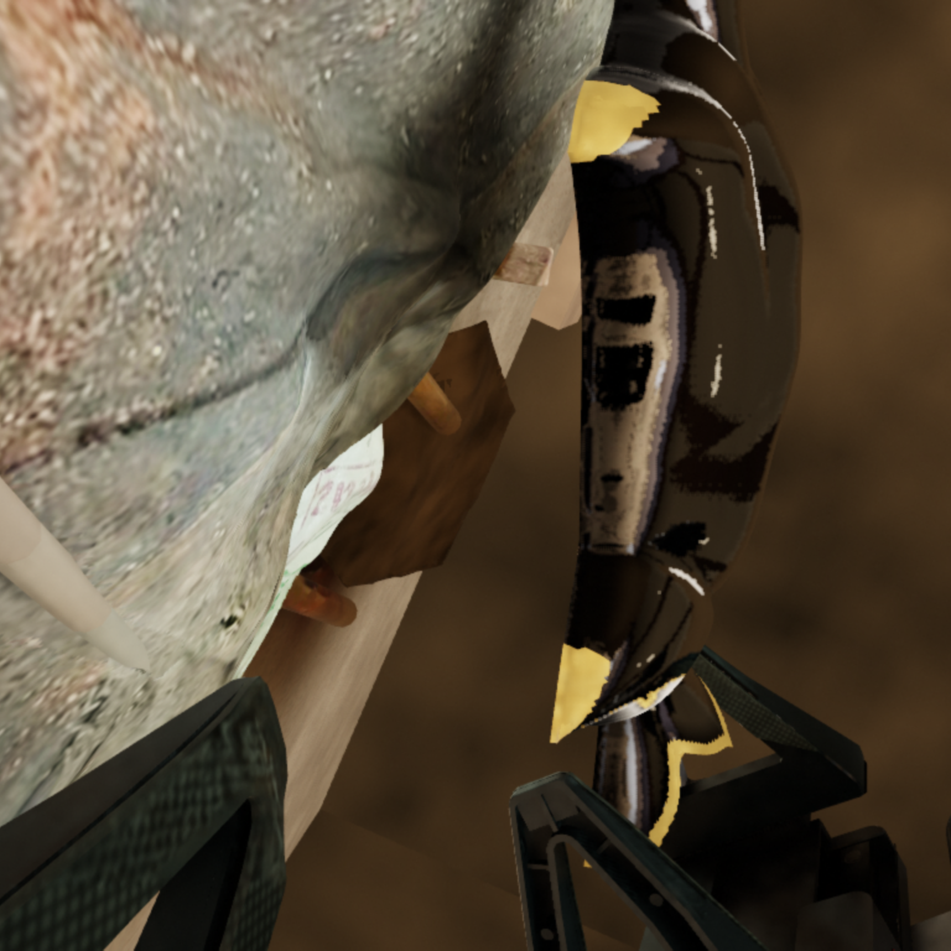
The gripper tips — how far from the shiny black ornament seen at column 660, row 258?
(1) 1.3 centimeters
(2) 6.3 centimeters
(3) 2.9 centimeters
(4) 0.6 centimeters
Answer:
(2)
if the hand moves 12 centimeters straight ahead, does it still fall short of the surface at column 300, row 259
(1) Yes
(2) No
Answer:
(2)
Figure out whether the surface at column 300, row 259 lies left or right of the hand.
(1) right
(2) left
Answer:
(2)
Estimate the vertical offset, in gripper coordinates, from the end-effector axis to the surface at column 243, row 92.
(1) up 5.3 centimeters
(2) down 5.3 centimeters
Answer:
(1)
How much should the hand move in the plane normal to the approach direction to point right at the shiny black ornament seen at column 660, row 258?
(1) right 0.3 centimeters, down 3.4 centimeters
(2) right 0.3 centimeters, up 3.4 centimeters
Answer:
(2)
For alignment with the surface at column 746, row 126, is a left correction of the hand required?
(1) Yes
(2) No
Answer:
(2)
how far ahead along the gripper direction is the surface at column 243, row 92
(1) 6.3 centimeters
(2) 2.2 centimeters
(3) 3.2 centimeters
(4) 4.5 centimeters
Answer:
(1)
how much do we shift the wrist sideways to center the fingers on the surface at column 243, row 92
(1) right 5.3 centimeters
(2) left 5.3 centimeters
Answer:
(2)
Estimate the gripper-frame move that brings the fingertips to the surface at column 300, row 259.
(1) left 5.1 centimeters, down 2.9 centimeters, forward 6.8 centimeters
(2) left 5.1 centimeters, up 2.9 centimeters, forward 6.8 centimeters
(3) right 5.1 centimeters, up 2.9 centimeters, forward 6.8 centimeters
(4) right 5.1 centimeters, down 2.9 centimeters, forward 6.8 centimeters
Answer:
(2)
